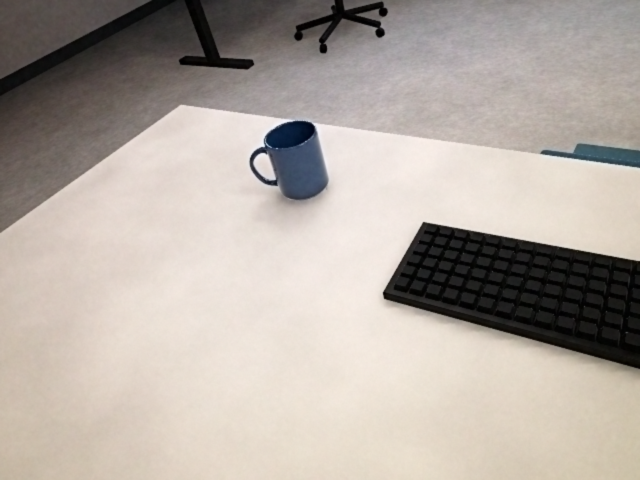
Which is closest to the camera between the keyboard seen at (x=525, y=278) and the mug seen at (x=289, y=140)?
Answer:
keyboard
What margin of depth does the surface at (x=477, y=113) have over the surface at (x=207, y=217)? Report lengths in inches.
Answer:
55.5
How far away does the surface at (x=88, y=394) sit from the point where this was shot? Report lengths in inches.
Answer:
22.4
